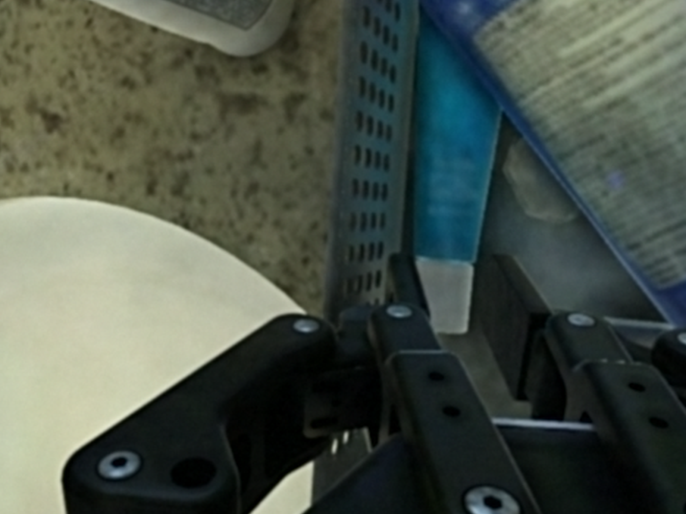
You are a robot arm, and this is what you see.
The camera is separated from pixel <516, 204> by 19.6cm.
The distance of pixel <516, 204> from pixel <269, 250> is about 8.1cm.
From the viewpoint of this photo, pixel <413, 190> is 20.2cm away.
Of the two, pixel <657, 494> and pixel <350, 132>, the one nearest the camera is pixel <657, 494>.
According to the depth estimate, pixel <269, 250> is 21.6cm from the camera.
